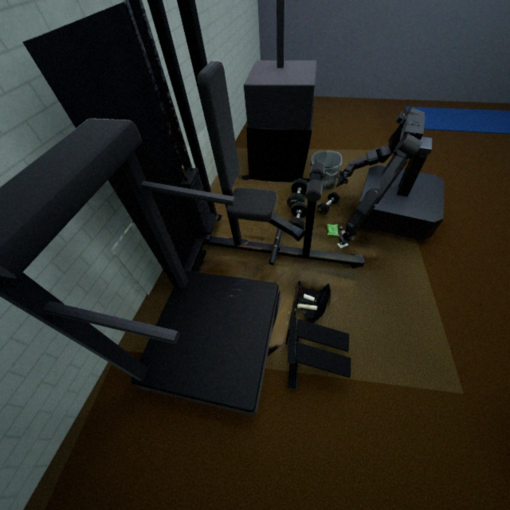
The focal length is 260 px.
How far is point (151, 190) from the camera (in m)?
1.140
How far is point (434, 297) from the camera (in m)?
1.815
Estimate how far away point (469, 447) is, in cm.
130.6
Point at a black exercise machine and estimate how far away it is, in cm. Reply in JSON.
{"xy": [322, 359], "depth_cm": 143.7}
